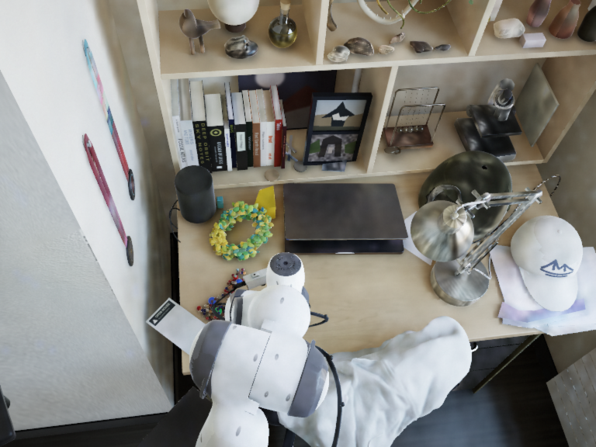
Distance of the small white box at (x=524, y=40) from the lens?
Roughly 1.49 m
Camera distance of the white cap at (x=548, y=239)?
Roughly 1.64 m
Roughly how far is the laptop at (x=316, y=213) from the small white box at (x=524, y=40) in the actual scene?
Roughly 0.73 m
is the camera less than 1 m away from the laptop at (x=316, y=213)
No
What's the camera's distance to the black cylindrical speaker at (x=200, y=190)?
Roughly 1.62 m
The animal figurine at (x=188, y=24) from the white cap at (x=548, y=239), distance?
Roughly 1.12 m
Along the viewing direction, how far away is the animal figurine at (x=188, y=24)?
Roughly 1.34 m
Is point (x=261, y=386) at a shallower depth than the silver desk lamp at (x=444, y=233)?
Yes
